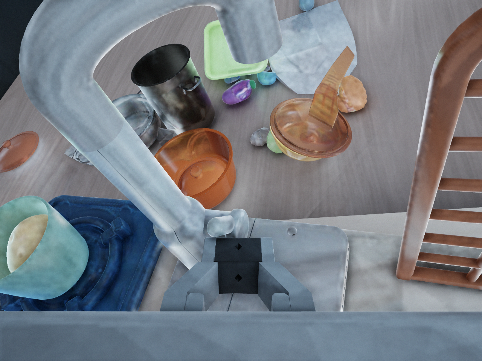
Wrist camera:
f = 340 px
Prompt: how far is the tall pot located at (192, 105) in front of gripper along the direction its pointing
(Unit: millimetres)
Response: 269 millimetres

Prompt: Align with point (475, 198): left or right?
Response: right

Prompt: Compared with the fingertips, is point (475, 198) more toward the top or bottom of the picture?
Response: top

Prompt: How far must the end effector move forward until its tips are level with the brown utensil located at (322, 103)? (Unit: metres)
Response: 0.215 metres

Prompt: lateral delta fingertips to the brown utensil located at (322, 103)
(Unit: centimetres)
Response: right by 8.2 centimetres

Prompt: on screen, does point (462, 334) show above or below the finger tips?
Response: below

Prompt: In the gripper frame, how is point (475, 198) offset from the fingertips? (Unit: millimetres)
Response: right by 199 millimetres; down by 54 millimetres; forward by 126 millimetres

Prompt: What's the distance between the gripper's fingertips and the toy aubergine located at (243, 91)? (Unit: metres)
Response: 0.310 metres

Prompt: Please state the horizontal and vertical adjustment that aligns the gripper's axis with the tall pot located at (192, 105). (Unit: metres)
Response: left by 0.055 metres; down by 0.017 metres

